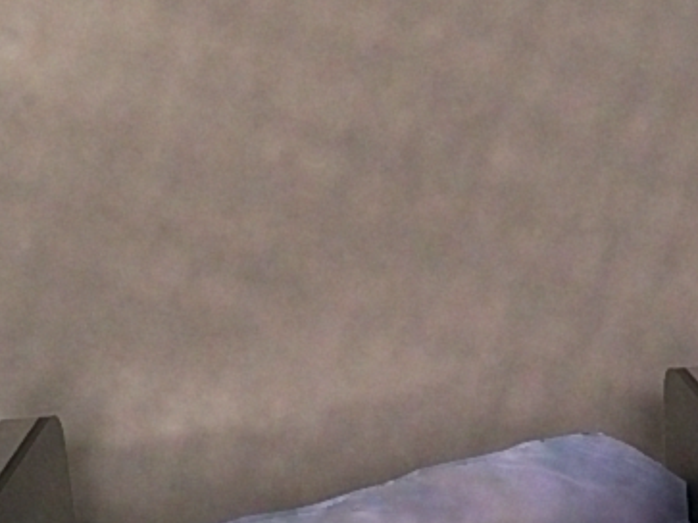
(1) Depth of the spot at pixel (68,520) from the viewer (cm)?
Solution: 14.8 centimeters
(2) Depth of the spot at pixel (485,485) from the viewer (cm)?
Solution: 14.3 centimeters
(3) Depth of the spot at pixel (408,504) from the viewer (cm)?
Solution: 14.5 centimeters
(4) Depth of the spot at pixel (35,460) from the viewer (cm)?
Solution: 13.5 centimeters
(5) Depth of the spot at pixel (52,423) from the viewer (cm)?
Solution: 14.4 centimeters
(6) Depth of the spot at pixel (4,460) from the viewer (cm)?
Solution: 13.1 centimeters
